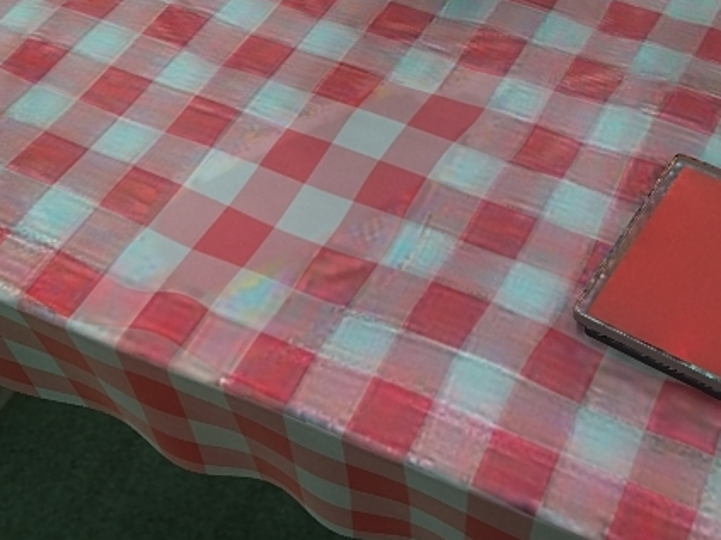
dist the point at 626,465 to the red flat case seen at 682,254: 11.4 cm
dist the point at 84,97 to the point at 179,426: 20.3 cm
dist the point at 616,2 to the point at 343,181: 21.7 cm
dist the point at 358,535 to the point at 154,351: 16.4 cm
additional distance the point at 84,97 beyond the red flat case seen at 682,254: 11.2 cm
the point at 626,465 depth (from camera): 50.4 cm
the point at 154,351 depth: 55.5 cm
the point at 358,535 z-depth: 63.1 cm
